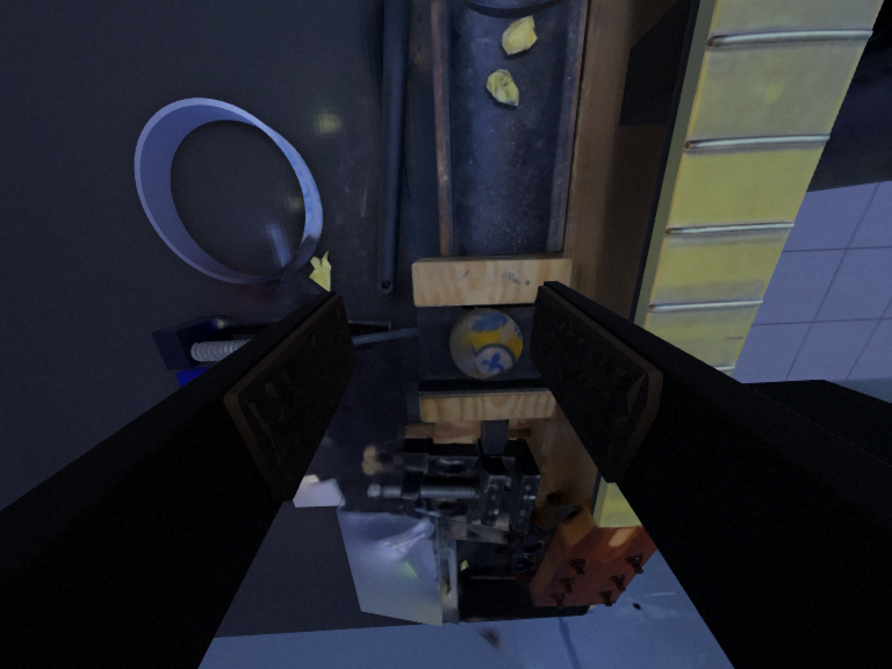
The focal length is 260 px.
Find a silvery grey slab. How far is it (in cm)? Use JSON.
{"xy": [397, 568], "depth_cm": 26.0}
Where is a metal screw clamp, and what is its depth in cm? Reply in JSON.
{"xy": [444, 468], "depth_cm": 20.5}
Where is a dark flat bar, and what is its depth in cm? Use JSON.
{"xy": [394, 155], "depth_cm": 15.5}
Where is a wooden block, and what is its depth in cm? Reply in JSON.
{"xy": [538, 401], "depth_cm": 16.5}
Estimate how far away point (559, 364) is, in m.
0.064
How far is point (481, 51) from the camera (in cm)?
12.7
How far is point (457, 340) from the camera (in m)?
0.153
